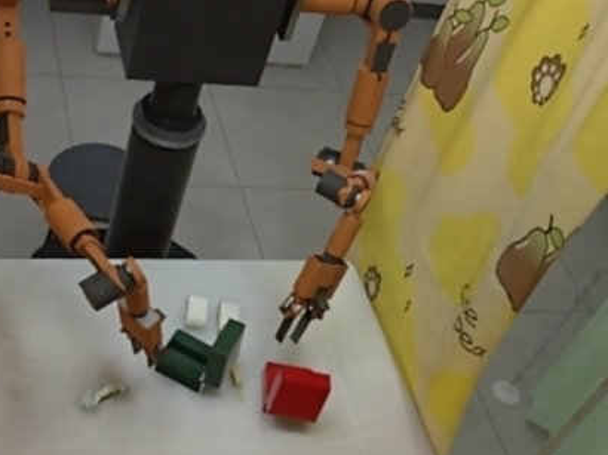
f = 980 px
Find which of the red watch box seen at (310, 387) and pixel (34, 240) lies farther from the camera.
Pixel (34, 240)
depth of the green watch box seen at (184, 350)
2.0 meters
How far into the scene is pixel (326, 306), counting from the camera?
1.9 meters
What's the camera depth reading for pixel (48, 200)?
1.7 meters
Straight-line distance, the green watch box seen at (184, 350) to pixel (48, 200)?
0.5 meters
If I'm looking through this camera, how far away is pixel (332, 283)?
1.9 meters
